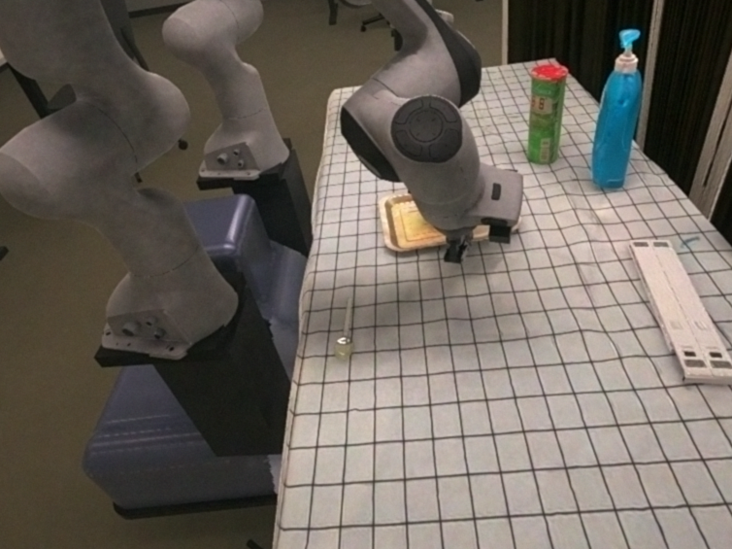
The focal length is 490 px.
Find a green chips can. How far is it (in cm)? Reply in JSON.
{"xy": [549, 132], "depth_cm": 101.6}
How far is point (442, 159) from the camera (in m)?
0.464
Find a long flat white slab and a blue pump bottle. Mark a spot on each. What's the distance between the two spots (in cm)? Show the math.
Long flat white slab: pixel (682, 302), depth ≈ 70.8 cm
Blue pump bottle: pixel (616, 112), depth ≈ 86.2 cm
Gap across the image ≈ 30.7 cm
Depth gap = 86.2 − 70.8 = 15.4 cm
Distance = √(gap across the image² + depth gap²) = √(30.7² + 15.4²) = 34.3 cm
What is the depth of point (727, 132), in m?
1.098
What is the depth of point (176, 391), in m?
0.857
